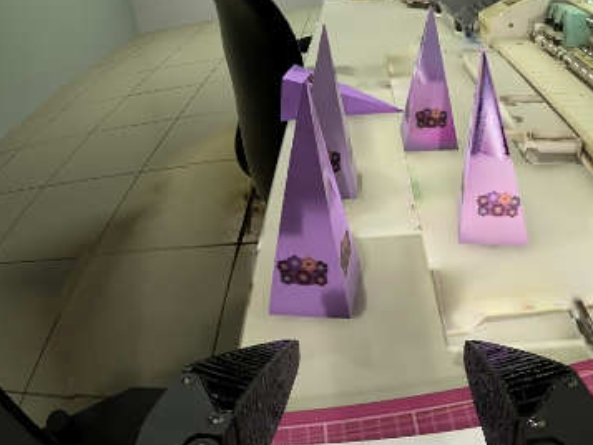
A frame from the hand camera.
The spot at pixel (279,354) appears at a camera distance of 0.153 meters.
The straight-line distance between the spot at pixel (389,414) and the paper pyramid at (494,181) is 0.182 meters.
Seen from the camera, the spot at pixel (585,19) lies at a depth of 0.569 meters.
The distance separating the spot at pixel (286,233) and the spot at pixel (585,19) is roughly 0.623 meters.
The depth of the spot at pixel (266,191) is 1.056 meters.
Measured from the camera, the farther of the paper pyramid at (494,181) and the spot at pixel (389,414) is the paper pyramid at (494,181).
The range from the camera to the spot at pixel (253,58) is 0.829 meters.
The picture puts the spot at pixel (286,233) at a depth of 0.284 meters.
